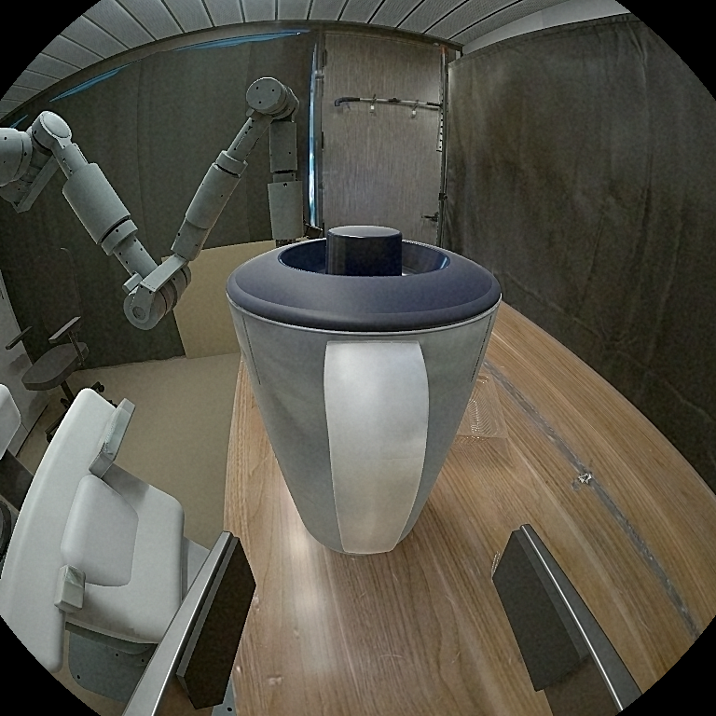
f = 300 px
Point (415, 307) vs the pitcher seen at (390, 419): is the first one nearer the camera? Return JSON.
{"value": false}
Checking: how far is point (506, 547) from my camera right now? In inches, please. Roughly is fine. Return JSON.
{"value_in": 3}
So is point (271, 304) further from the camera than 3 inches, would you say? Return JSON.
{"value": true}
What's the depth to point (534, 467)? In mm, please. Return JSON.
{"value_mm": 347}
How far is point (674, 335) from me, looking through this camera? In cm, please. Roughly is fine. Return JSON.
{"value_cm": 34}
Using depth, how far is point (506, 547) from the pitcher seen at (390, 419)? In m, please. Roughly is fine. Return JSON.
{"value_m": 0.06}
